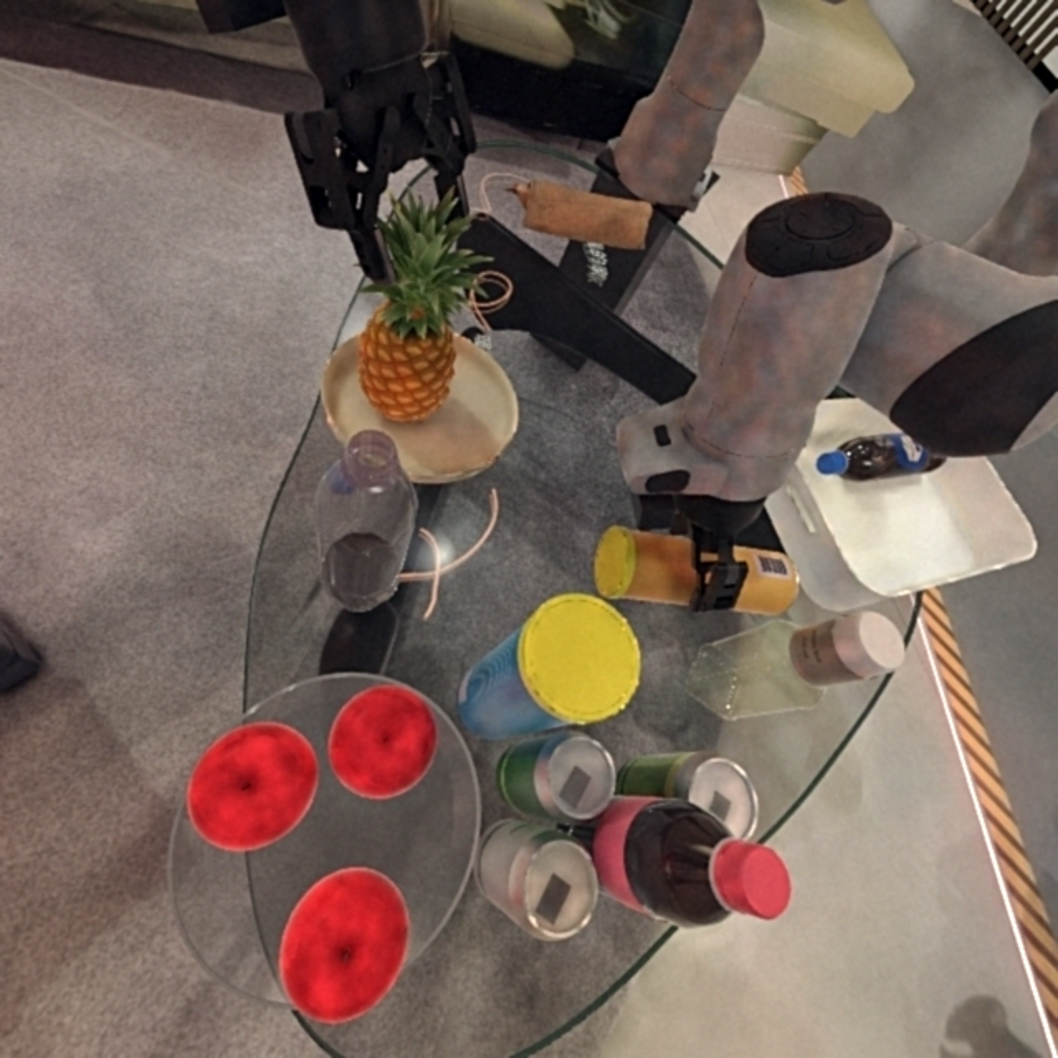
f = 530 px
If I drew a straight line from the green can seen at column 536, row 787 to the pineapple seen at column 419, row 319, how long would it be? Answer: 0.368 metres
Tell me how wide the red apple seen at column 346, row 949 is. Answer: 0.073 metres
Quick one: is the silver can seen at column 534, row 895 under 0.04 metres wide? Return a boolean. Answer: false
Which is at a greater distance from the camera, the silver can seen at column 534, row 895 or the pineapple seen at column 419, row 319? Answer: the pineapple
